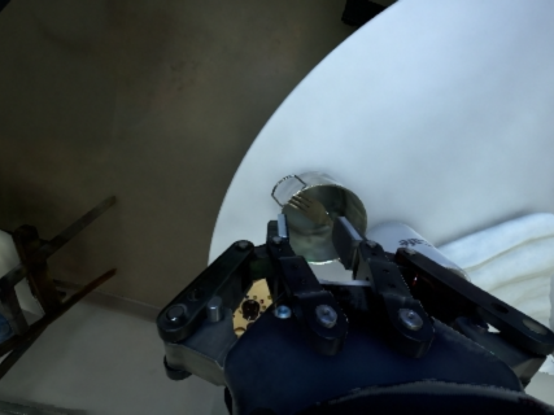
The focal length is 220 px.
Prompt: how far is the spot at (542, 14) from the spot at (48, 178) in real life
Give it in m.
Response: Approx. 1.547 m.

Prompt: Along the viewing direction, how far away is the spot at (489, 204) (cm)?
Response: Approx. 30.3 cm.

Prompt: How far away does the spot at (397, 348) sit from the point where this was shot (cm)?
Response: Approx. 6.5 cm.

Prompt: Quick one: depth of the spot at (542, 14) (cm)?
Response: Approx. 22.6 cm.

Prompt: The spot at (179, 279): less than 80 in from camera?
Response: Yes.

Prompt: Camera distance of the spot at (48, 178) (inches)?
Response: Approx. 39.7 in.

